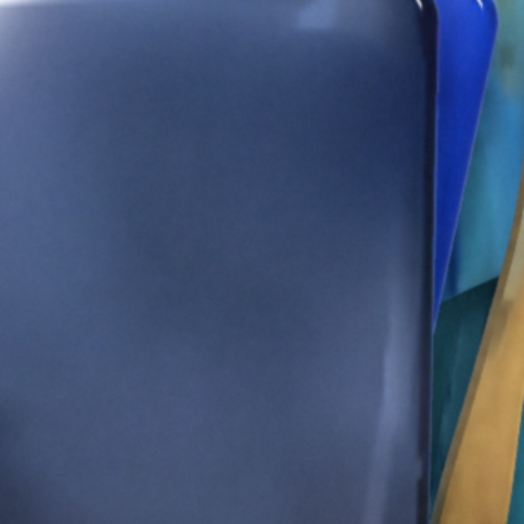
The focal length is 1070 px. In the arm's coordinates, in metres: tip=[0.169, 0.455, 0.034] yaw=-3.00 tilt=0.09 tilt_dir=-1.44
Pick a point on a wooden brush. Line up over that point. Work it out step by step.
Wooden brush: pixel (483, 463)
Spot straight below the gripper: (175, 479)
Gap right in the image ≈ 0.052 m
Gap up in the image ≈ -0.001 m
Image right, in the arm's axes = (cos(yaw), sin(yaw)) = (cos(-3.00), sin(-3.00)) = (-0.990, -0.141)
Image up, in the arm's axes = (-sin(yaw), cos(yaw)) = (0.141, -0.990)
Move = gap right * image right + gap up * image up = 0.052 * (-0.990, -0.141) + (-0.001) * (0.141, -0.990) = (-0.052, -0.006) m
Goal = tip + move = (0.169, 0.455) + (-0.052, -0.006) = (0.117, 0.449) m
Distance to move = sqrt((-0.052)^2 + (-0.006)^2) = 0.052 m
Lined up to begin with (within 0.02 m)? 0.052 >= 0.02, so no
